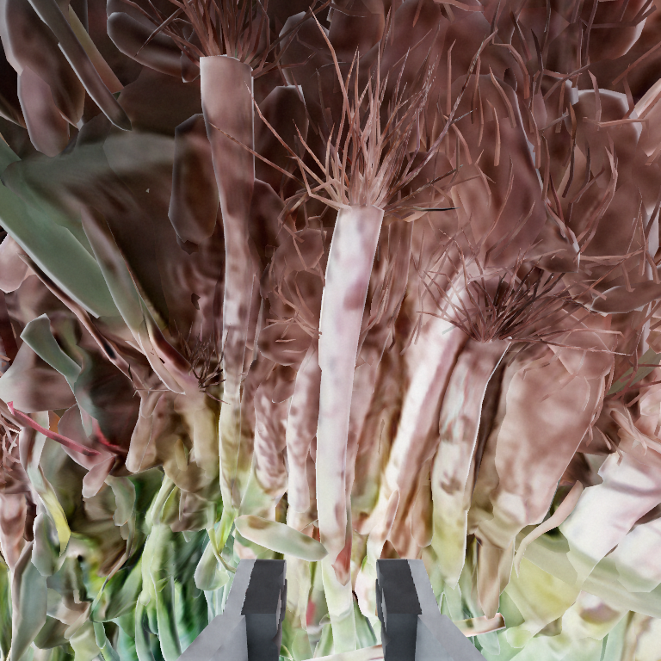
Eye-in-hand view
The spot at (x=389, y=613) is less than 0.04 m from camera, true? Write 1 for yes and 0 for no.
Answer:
0
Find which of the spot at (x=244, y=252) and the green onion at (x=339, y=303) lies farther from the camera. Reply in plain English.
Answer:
Of the two, the spot at (x=244, y=252) and the green onion at (x=339, y=303), the farther is the spot at (x=244, y=252).
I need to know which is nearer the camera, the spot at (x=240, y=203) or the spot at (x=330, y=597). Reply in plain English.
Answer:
Of the spot at (x=240, y=203) and the spot at (x=330, y=597), the camera is closer to the spot at (x=240, y=203).
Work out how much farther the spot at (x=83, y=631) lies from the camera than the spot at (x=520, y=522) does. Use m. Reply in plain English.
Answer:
From the viewpoint, the spot at (x=83, y=631) is farther than the spot at (x=520, y=522) by approximately 0.078 m.
